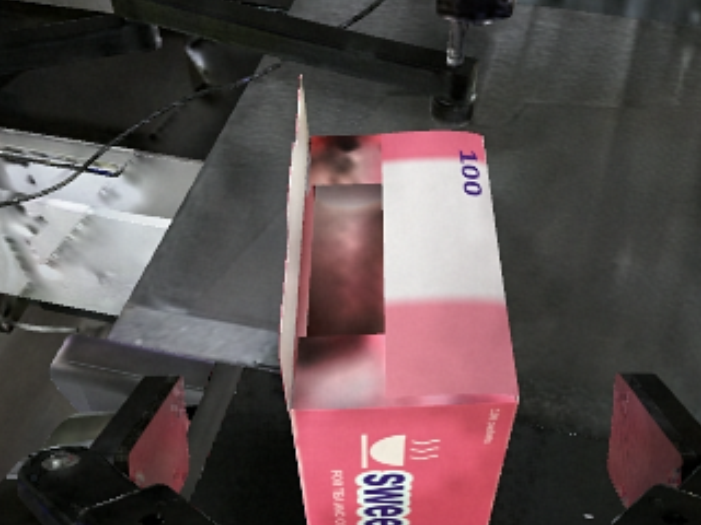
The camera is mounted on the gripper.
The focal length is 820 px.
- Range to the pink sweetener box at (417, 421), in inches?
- 9.5 inches from the camera.
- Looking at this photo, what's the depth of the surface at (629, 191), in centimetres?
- Somewhere near 51.4 centimetres.
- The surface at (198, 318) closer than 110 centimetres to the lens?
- yes
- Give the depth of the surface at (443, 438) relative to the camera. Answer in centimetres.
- Maybe 25.1 centimetres.
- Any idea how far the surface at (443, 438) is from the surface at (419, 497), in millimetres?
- 42 millimetres or so.
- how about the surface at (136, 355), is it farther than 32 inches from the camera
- no
